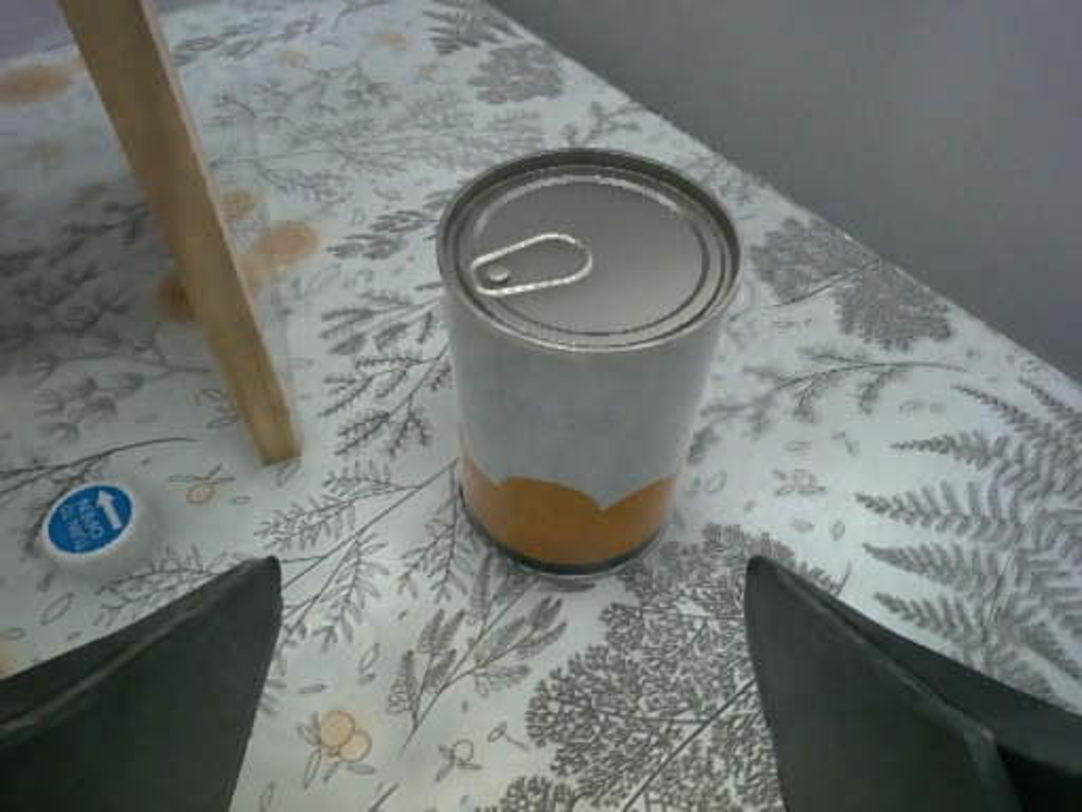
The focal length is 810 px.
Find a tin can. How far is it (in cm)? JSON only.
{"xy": [628, 305], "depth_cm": 18.9}
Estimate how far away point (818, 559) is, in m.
0.27
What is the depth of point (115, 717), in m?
0.09
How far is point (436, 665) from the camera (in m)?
0.24
